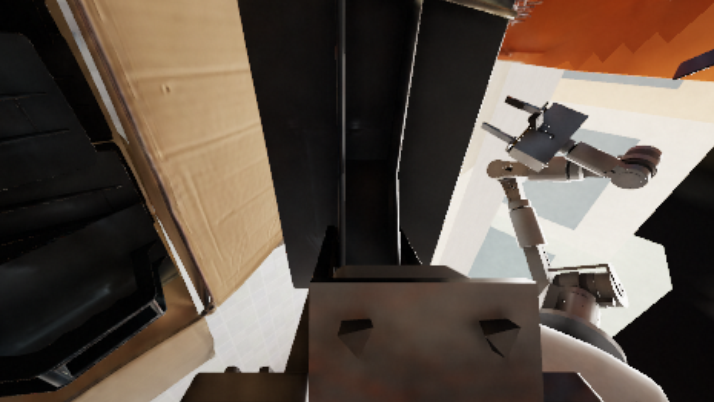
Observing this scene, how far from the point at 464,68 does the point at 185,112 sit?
0.550ft

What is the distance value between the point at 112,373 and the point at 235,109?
0.815ft

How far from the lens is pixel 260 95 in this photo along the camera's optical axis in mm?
103

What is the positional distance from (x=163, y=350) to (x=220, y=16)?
0.302 meters

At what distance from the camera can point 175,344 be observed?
24.0 cm

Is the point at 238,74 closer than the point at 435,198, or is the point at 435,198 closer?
the point at 435,198

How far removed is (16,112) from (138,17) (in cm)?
11.0

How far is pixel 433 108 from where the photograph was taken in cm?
11.0

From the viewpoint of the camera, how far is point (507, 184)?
2.784ft

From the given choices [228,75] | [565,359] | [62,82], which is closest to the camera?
[228,75]

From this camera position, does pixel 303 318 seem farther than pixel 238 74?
No

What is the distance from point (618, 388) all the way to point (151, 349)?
0.644 metres

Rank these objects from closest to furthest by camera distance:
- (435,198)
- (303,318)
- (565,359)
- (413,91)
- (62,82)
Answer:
(303,318)
(413,91)
(435,198)
(62,82)
(565,359)

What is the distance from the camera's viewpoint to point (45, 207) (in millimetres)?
176

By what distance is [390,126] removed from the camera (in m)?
0.115

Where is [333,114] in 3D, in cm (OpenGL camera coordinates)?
(-1.1, 4.1, -11.0)

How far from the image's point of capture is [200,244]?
0.659ft

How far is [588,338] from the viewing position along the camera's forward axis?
19.63 inches

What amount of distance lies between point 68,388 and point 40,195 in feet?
0.522

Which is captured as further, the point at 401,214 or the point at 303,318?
the point at 401,214

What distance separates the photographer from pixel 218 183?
0.651 ft

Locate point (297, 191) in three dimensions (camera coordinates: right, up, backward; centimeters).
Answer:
(-3.6, 0.6, -13.9)

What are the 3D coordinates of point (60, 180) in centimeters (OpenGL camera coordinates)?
(-22.9, 1.6, -17.4)
